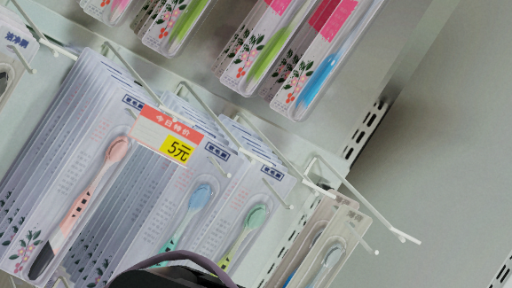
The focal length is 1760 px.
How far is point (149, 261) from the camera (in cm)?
155.6
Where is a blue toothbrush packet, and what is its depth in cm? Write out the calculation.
Pixel: (301, 94)
Edges: (312, 41), (345, 64)
Apparent size = √((345 − 312)² + (64 − 41)²) = 40 px
True size ≈ 4.4 cm
Distance from the camera = focal length × true size ÷ apparent size = 1760 × 4.4 ÷ 40 = 193.6 cm
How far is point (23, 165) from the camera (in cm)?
193.2
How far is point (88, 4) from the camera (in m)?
1.846
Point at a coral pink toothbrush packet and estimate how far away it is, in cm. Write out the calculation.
Pixel: (35, 243)
Edges: (20, 279), (139, 97)
Apparent size = √((139 − 20)² + (279 − 97)²) = 217 px
True size ≈ 23.0 cm
Distance from the camera = focal length × true size ÷ apparent size = 1760 × 23.0 ÷ 217 = 186.5 cm
